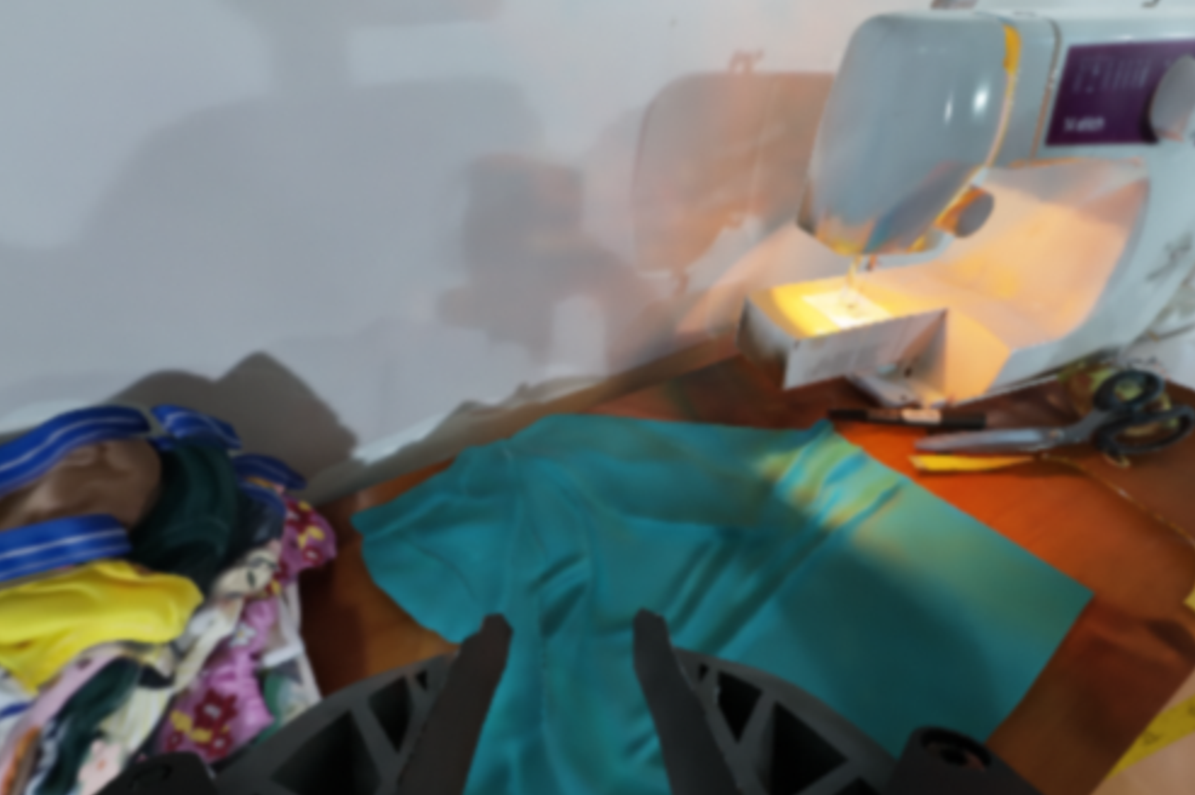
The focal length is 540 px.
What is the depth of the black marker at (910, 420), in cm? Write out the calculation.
True span ~ 10.7 cm
Endpoints: (865, 420), (986, 420)
Span in the image = 986 - 865 = 121 px
Depth = focal length * true span / span in the image = 540 * 10.7 / 121 = 47.8 cm
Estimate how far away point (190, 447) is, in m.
0.30
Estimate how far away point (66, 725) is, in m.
0.23
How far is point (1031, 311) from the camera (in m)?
0.50
